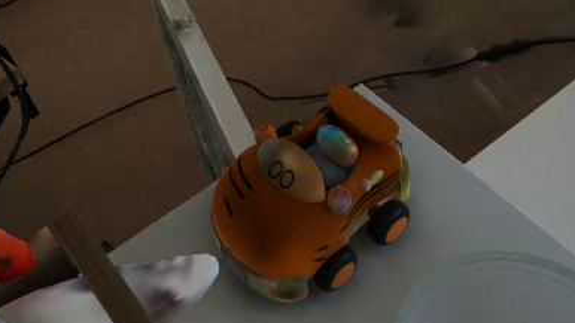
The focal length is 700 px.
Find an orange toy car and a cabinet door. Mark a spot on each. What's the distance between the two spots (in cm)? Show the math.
Orange toy car: pixel (297, 197), depth ≈ 37.8 cm
Cabinet door: pixel (216, 110), depth ≈ 65.3 cm
Gap in the image plane ≈ 6.8 cm
Depth gap = 65.3 − 37.8 = 27.5 cm
Straight-line distance = √(gap in the image plane² + depth gap²) = √(6.8² + 27.5²) = 28.3 cm
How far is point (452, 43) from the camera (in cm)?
199.2
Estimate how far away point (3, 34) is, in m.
2.34
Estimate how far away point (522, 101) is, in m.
1.82
